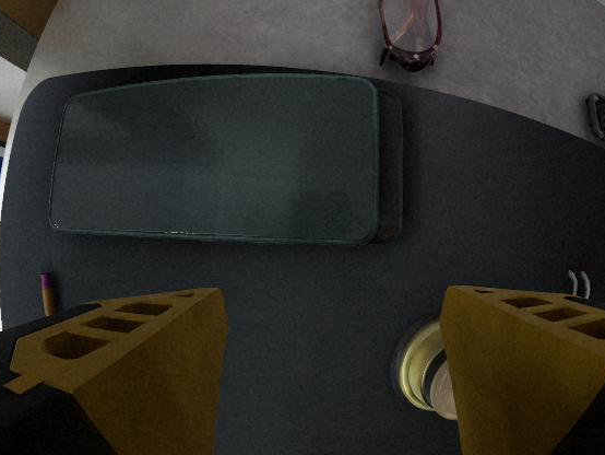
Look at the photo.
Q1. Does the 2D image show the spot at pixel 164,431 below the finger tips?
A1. yes

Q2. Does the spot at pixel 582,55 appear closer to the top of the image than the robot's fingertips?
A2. yes

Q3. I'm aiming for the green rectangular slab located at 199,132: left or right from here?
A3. left

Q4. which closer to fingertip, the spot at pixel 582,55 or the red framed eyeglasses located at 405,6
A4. red framed eyeglasses located at 405,6

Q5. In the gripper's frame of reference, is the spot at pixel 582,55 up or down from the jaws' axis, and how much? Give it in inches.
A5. 5 up

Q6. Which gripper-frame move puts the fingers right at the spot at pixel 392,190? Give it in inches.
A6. 1 right, 1 up and 3 forward

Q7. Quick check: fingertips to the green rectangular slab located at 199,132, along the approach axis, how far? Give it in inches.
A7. 3

